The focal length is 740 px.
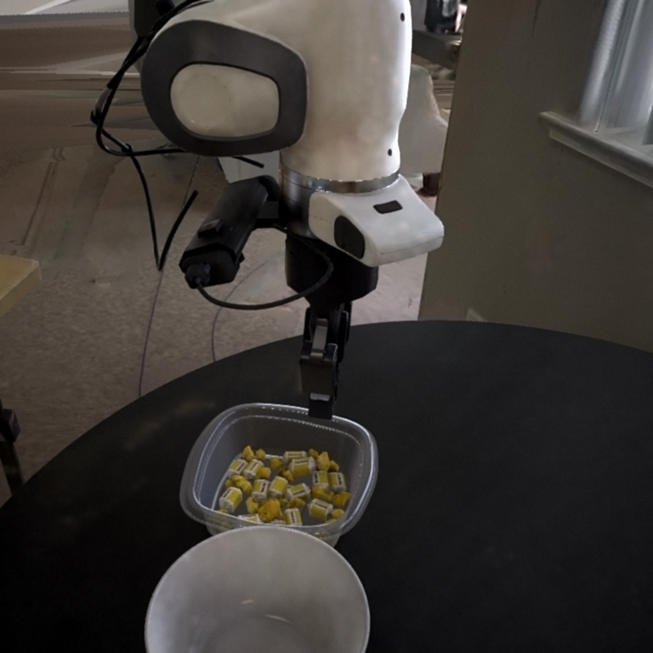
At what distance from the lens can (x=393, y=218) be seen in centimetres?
50.0

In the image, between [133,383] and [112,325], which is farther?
[112,325]

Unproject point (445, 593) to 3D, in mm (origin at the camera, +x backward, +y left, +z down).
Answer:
(-643, -104, 234)

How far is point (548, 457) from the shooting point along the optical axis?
0.80 metres

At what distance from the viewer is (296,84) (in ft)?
1.52

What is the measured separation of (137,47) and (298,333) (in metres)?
1.79

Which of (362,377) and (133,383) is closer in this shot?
(362,377)

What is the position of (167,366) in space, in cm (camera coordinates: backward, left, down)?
(-212.1, 45.7, 11.4)

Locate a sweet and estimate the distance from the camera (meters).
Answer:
[297, 465], 0.740 meters

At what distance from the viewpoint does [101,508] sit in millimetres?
701

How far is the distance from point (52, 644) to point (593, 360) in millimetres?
709

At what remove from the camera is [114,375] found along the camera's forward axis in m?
2.07

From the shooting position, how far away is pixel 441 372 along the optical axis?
91.6 cm

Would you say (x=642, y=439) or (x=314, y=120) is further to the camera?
(x=642, y=439)

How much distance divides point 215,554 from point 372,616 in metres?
0.15

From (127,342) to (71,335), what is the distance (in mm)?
174

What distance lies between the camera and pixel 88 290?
2.45 meters

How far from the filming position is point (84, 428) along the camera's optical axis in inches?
74.10
